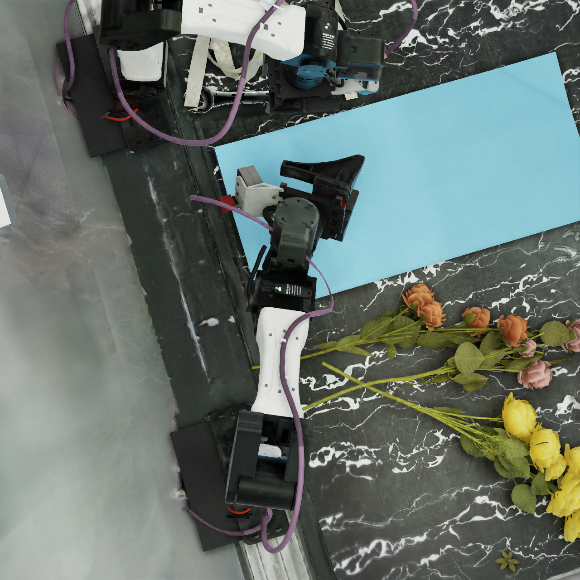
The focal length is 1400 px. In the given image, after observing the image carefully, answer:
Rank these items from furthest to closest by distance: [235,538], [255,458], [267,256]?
[235,538], [267,256], [255,458]

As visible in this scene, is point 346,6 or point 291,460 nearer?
point 291,460

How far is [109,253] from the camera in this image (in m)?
2.094

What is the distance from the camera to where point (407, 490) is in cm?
209.1

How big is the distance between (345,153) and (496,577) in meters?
0.675

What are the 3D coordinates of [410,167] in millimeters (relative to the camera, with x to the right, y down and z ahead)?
(184, -187, 2136)

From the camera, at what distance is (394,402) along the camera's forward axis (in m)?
2.104

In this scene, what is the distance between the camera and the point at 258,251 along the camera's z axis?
6.898 ft

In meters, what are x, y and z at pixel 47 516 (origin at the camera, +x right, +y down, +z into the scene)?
(-0.355, 0.331, 2.047)

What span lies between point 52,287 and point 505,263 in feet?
2.249

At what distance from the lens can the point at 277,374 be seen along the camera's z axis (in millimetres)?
1706

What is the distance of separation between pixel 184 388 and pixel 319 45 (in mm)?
574

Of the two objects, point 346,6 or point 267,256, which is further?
point 346,6

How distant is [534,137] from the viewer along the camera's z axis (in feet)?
7.078

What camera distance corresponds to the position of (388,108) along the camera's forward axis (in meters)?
2.143

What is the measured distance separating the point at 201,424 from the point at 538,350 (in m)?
0.524

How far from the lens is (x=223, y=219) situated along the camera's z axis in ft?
6.959
